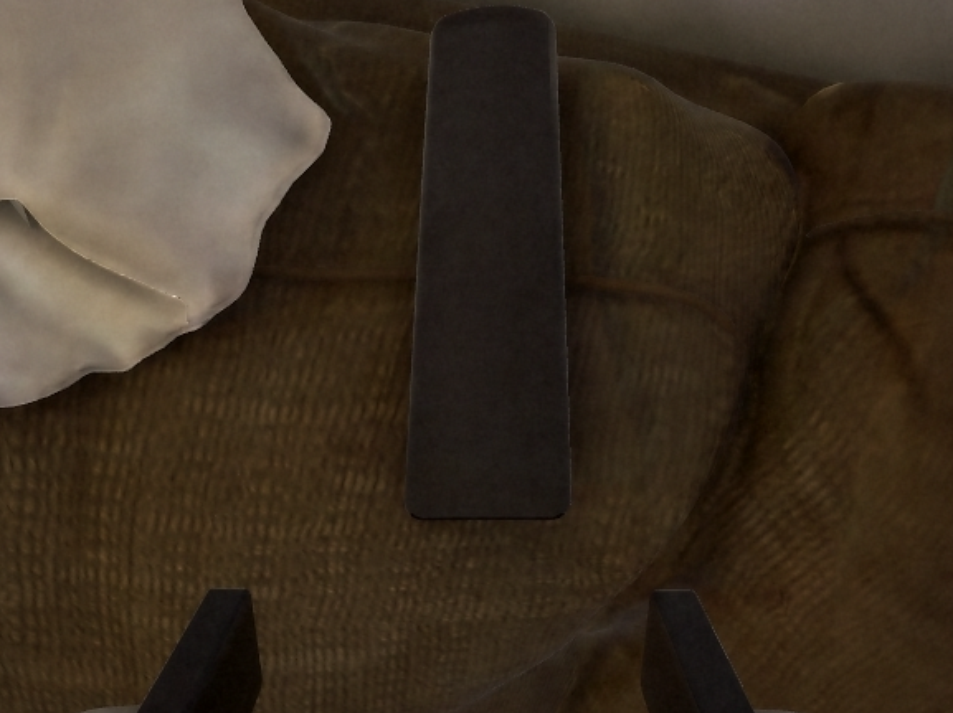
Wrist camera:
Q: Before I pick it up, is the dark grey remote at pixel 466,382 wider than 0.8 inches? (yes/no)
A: yes
